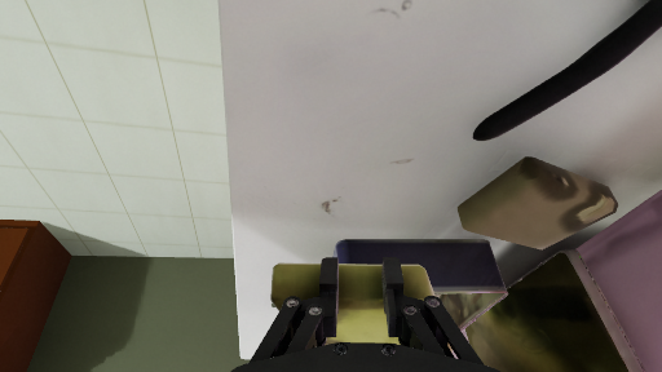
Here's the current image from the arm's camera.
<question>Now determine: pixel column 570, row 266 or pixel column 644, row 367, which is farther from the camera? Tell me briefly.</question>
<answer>It would be pixel column 570, row 266.</answer>
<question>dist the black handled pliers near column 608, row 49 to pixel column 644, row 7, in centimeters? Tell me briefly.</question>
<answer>Roughly 1.9 centimeters.</answer>
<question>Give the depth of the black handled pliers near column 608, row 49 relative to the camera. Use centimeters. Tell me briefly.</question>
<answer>The depth is 16.6 centimeters.</answer>
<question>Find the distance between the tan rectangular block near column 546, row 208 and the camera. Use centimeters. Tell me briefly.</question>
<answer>About 24.7 centimeters.</answer>
